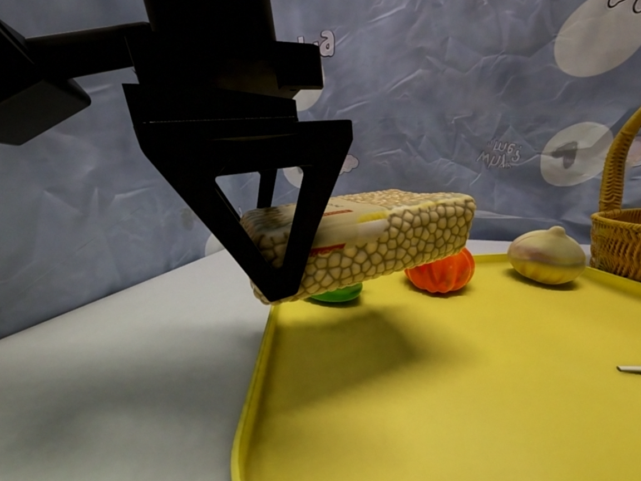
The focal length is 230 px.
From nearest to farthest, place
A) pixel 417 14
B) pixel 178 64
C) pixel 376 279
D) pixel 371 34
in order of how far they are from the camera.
pixel 178 64 < pixel 376 279 < pixel 417 14 < pixel 371 34

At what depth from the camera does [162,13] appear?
0.093 metres

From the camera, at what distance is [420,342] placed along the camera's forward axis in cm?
20.7

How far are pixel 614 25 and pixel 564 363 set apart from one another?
62.8cm

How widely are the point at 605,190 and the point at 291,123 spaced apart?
1.734 feet

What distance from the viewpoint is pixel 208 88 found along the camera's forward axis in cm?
6.4

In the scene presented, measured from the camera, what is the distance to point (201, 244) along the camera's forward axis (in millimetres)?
508

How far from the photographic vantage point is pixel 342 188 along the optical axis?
0.643m

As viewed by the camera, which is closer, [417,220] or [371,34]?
[417,220]

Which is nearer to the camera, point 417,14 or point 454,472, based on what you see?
point 454,472

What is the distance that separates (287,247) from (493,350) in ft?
0.674

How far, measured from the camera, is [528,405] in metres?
0.147

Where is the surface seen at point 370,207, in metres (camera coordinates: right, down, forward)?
(0.030, -0.019, 0.137)

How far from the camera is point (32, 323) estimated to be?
0.263 metres

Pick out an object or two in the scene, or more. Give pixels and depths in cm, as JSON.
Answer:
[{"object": "pale round vegetable", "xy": [530, 258], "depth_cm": 29.7}, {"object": "wicker handbasket", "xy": [616, 252], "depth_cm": 28.6}]

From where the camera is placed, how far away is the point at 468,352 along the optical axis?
193 mm

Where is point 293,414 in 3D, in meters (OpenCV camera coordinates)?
(-0.017, 0.112, 0.147)

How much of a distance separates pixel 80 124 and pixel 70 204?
0.111 m
